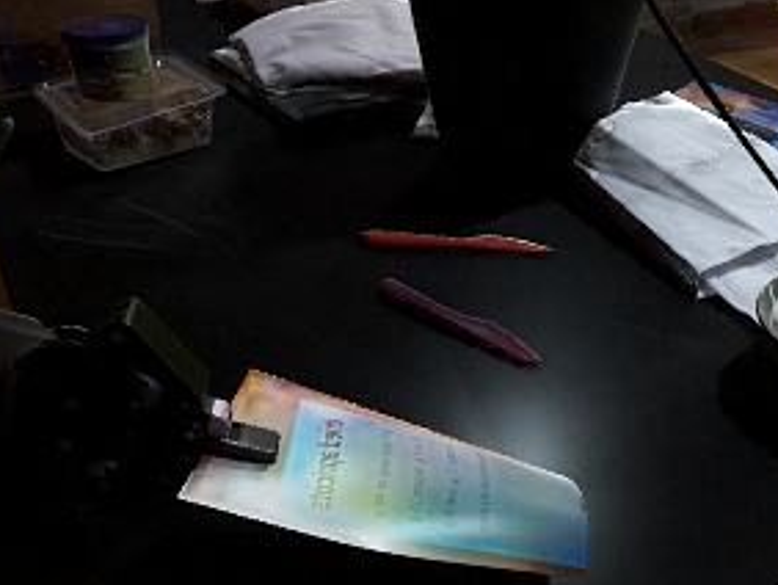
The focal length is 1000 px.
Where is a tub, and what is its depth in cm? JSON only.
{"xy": [128, 73], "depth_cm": 101.8}
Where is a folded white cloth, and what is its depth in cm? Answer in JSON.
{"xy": [346, 56], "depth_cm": 119.3}
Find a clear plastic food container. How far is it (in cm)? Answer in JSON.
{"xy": [172, 73], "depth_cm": 110.2}
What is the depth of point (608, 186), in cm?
95.7
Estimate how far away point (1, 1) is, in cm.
113.2
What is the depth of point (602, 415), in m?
0.722
